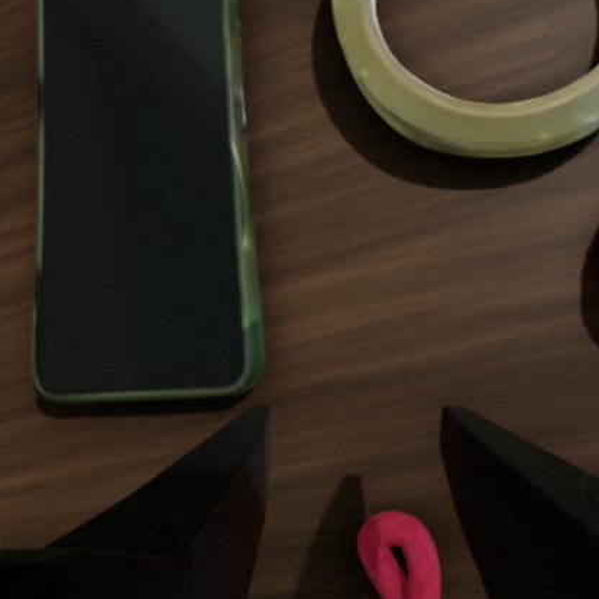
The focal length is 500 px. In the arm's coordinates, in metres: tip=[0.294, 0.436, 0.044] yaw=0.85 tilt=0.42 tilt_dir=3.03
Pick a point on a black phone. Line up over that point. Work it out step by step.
Black phone: pixel (117, 251)
Where the gripper would land: (378, 402)
Offset right in the picture ≈ -0.083 m
Offset up in the picture ≈ 0.046 m
Picture right, in the arm's axes = (cos(yaw), sin(yaw)) = (cos(0.85), sin(0.85)) = (0.660, 0.751)
Picture up, in the arm's axes = (-sin(yaw), cos(yaw)) = (-0.751, 0.660)
Move = offset right * picture right + offset up * picture up = -0.083 * (0.660, 0.751) + 0.046 * (-0.751, 0.660) = (-0.089, -0.032) m
New position = tip + move = (0.294, 0.436) + (-0.089, -0.032) = (0.205, 0.404) m
Length of the move = sqrt((-0.089)^2 + (-0.032)^2) = 0.095 m
Lined up before the move (within 0.02 m)? 0.095 >= 0.02, so no
